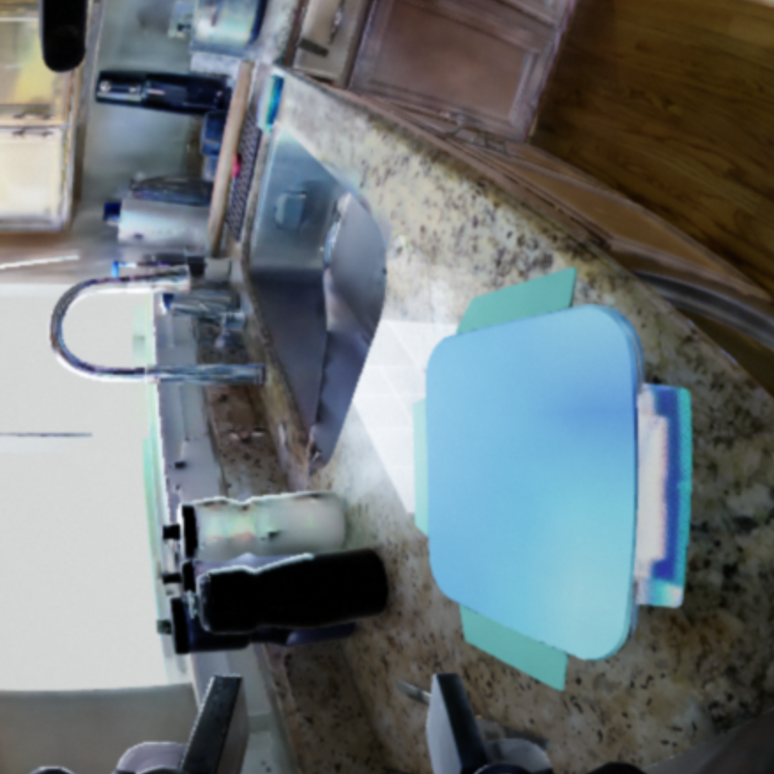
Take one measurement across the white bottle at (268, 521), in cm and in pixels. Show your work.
True size ≈ 7.7 cm
Edges: (266, 496), (272, 556)
Size in pixels = √((272 − 266)² + (556 − 496)²) = 60 px
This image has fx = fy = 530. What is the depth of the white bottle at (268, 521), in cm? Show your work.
Depth = focal length × true size / size in pixels = 530 × 7.7 / 60 = 68.0 cm
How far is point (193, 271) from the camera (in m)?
1.349
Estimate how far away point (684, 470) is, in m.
0.178
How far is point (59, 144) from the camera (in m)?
1.291
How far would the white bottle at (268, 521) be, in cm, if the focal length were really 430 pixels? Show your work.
Depth = focal length × true size / size in pixels = 430 × 7.7 / 60 = 55.2 cm
